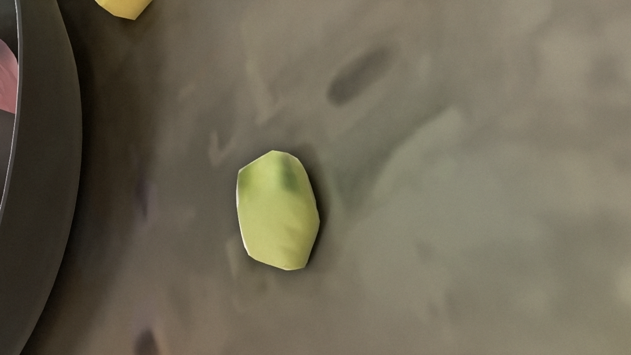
Can you tell if pixel (7, 99) is more than 100 millimetres away from the camera? Reply YES or NO.
YES
i need the depth for pixel (54, 108)
Give it in mm. Tell me briefly.
The camera is 223 millimetres from pixel (54, 108).
distance from the yellow-green chunk at (282, 179) to pixel (294, 238) (mm)? Tell me briefly.
About 17 millimetres.
How far is the yellow-green chunk at (282, 179) from me, looking through this camera (mm)? Tell me briefly.
191 millimetres.
Find the depth of pixel (57, 223). Give it in mm. Tell me briefly.
228 millimetres from the camera.
is pixel (294, 238) more distant from the lens than pixel (54, 39)
Reply YES or NO.
NO
Estimate the distance between the camera and pixel (16, 135). Give it in mm. Tell me briefly.
The depth is 201 millimetres.
